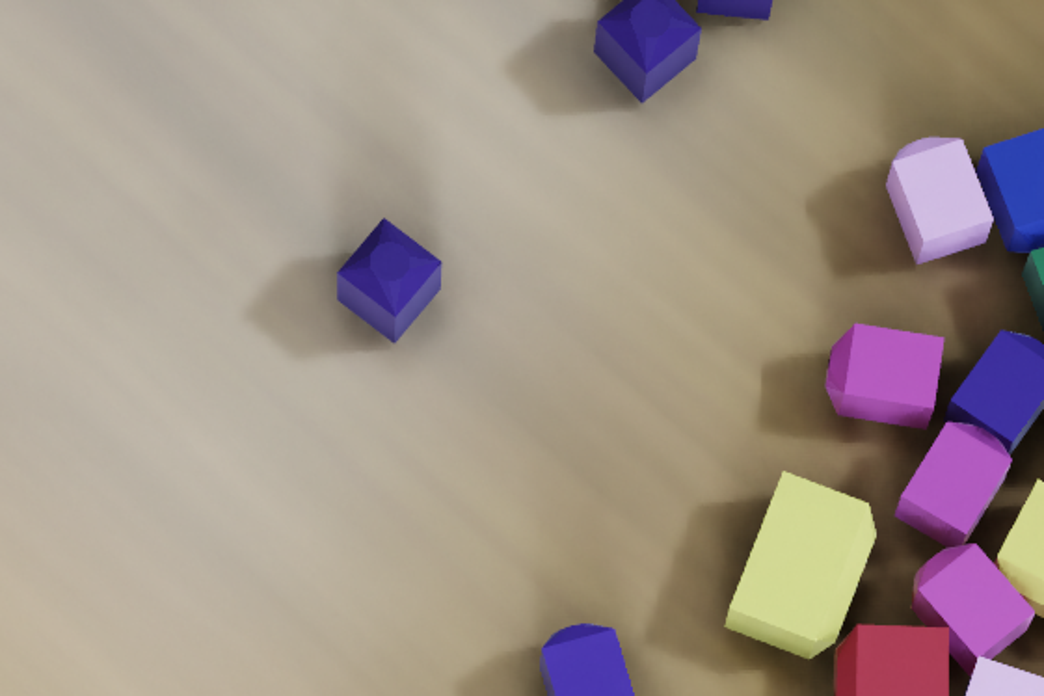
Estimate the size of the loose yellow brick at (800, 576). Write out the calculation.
Real size ≈ 1.7 cm
Opposite edges: (774, 645), (834, 491)
Size in the image = √((834 - 774)² + (645 - 491)²) = 165 px
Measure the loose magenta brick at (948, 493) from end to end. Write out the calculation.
Real size ≈ 1.3 cm
Opposite edges: (924, 534), (987, 431)
Size in the image = √((987 - 924)² + (534 - 431)²) = 121 px
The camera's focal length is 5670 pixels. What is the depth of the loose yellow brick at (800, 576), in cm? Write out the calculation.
Distance from the camera = focal length × real size / size in the image = 5670 × 1.7 / 165 = 58.4 cm
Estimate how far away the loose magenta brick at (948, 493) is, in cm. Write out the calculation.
Distance from the camera = focal length × real size / size in the image = 5670 × 1.3 / 121 = 60.9 cm
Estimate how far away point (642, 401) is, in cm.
61.1
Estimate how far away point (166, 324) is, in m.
0.613
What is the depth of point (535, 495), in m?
0.608
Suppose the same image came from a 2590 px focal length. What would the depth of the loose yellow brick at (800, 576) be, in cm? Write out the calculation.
Distance from the camera = focal length × real size / size in the image = 2590 × 1.7 / 165 = 26.7 cm
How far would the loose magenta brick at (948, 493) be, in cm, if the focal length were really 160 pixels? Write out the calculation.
Distance from the camera = focal length × real size / size in the image = 160 × 1.3 / 121 = 1.7 cm
